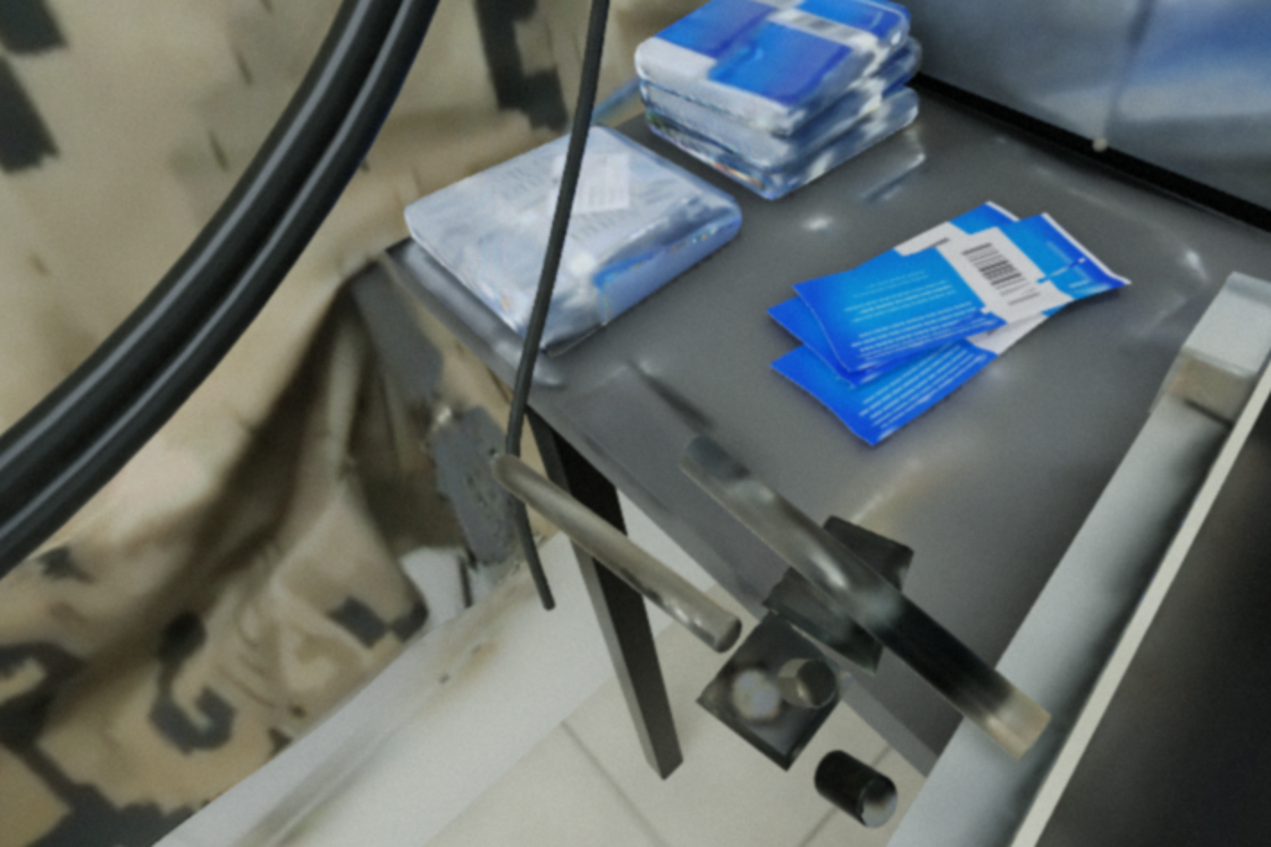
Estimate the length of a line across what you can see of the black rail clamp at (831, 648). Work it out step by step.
Real size ≈ 5.1 cm
Opposite edges: (770, 759), (892, 539)
Size in the image = √((892 − 770)² + (759 − 539)²) = 252 px
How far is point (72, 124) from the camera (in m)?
0.330
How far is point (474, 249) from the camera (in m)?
0.361
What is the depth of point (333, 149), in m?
0.184
